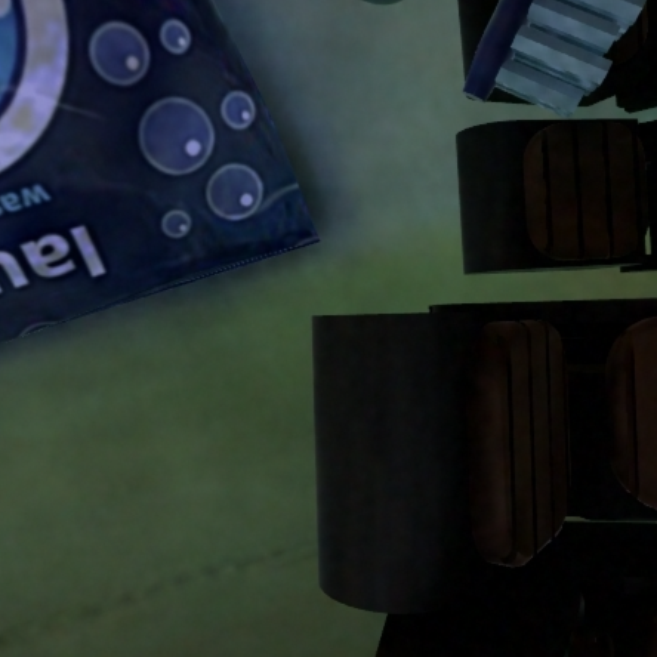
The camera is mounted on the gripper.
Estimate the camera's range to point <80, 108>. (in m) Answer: About 0.161 meters.
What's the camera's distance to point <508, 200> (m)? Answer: About 0.086 meters.
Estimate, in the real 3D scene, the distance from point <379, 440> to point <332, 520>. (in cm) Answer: About 0.7 centimeters.
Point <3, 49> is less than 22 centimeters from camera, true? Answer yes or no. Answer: Yes.
